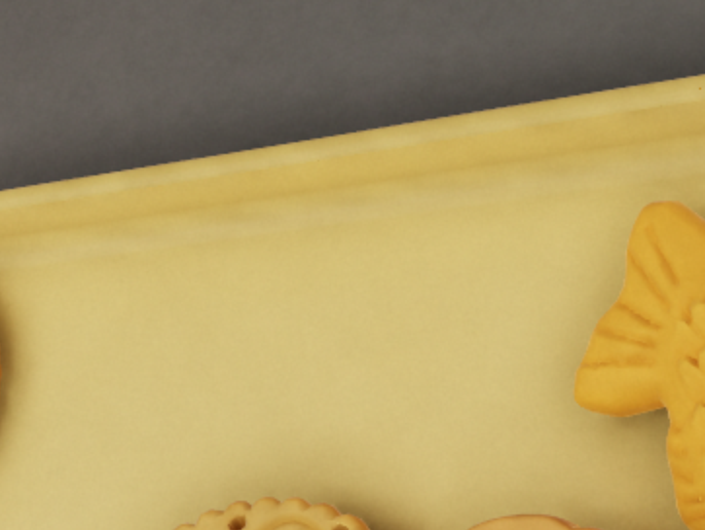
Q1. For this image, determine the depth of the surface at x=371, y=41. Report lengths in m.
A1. 0.287m, roughly.

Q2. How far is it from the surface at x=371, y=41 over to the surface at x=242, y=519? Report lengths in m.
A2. I get 0.088m.

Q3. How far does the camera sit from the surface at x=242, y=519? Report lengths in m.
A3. Around 0.244m.

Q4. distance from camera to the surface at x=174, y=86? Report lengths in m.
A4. 0.305m from the camera.

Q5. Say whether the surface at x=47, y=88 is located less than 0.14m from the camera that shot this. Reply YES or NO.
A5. NO

